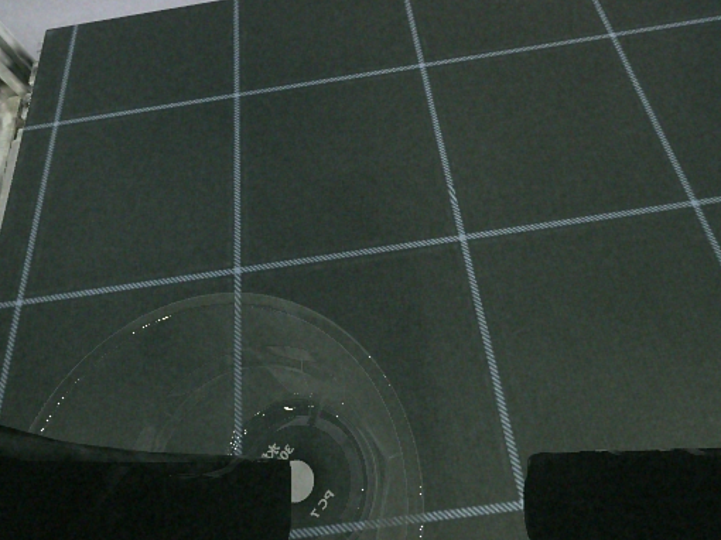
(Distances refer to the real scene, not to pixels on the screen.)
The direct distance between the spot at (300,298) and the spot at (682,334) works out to sixteen centimetres.
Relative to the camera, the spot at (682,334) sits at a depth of eighteen centimetres.
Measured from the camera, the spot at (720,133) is twenty-one centimetres away.
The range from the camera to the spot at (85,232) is twenty-two centimetres.
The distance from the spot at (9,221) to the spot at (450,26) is twenty-six centimetres.
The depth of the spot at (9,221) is twenty-three centimetres.
